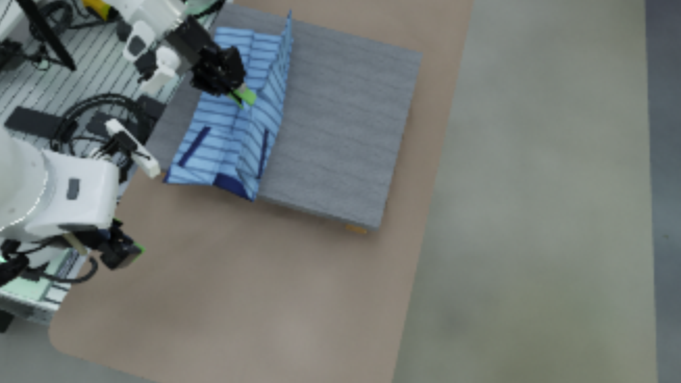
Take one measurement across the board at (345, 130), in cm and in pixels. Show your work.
Actual size ≈ 23.9 cm
Edges: (283, 115), (399, 144)
Size in the image = √((399 - 283)² + (144 - 115)²) = 120 px
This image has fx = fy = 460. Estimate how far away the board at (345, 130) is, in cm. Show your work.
Distance = focal length × actual size / size in the image = 460 × 23.9 / 120 = 91.6 cm
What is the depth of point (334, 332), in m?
0.836
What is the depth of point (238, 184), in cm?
84.5
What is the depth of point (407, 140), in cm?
103.5
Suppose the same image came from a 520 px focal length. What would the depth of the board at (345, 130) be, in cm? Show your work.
Distance = focal length × actual size / size in the image = 520 × 23.9 / 120 = 103.6 cm
